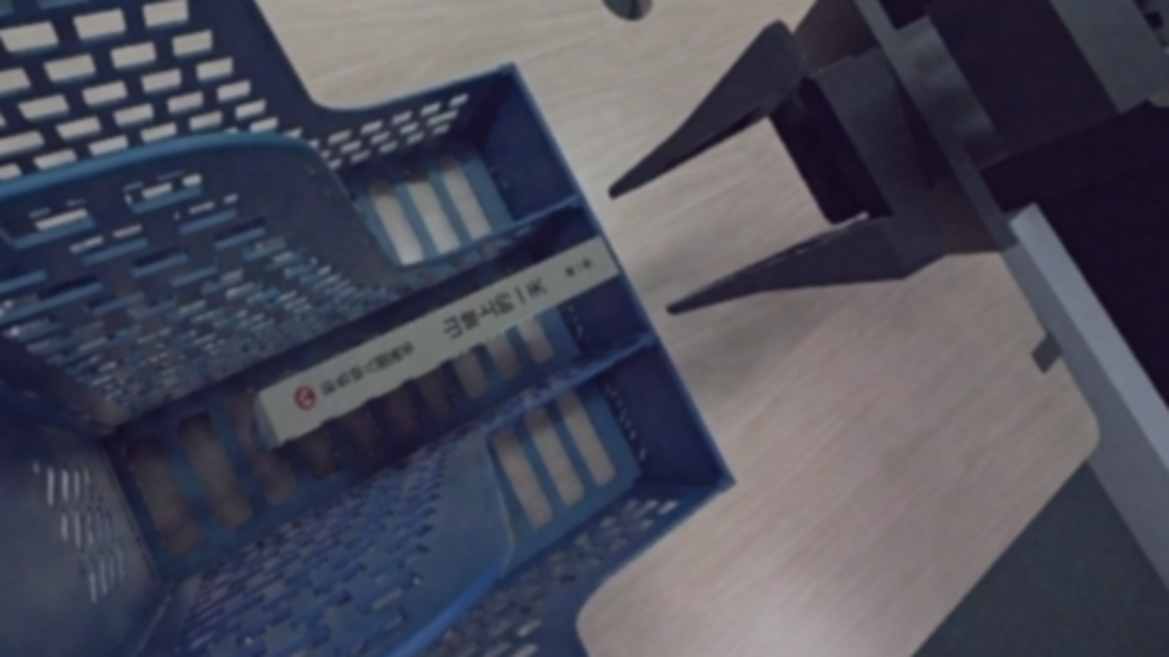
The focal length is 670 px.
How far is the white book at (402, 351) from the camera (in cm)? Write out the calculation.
Actual size ~ 13.5 cm
Opposite edges: (250, 428), (607, 250)
Size in pixels = sqrt((607 - 250)**2 + (428 - 250)**2) = 399 px
Distance = focal length * actual size / size in pixels = 670 * 13.5 / 399 = 22.7 cm
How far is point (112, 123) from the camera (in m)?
0.236
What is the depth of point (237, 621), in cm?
16.6
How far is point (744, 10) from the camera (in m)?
0.583
